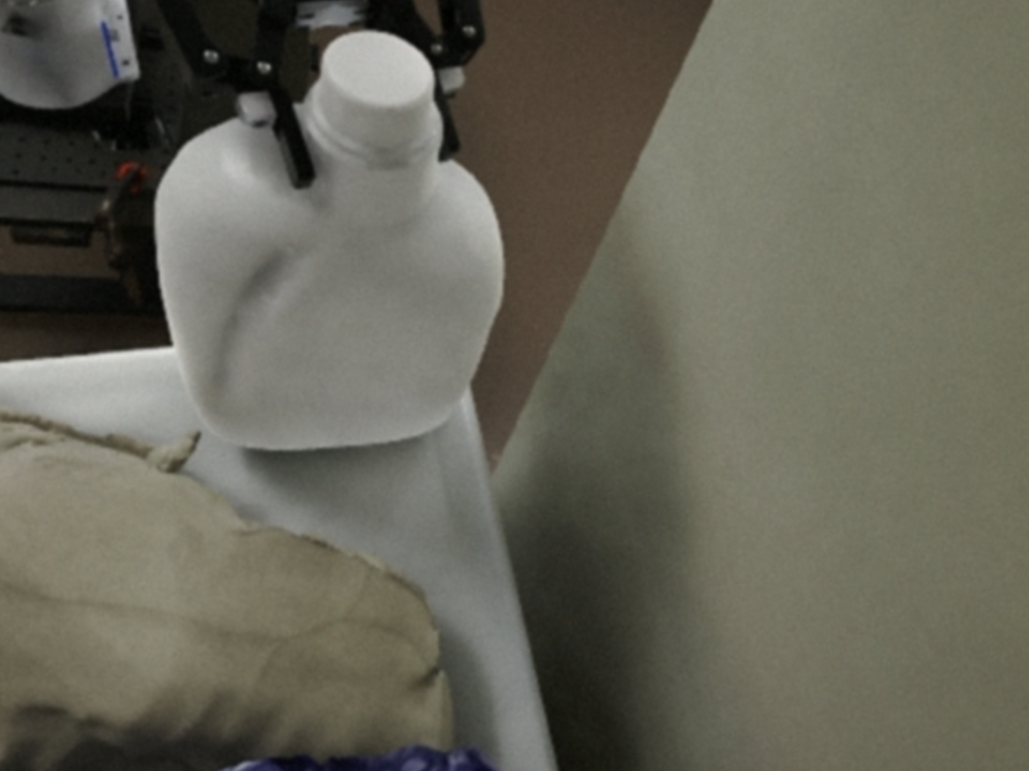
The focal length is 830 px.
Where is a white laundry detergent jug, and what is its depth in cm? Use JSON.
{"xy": [338, 259], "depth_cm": 38.7}
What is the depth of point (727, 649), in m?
0.523
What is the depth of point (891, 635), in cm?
37.7
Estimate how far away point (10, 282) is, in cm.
159.2
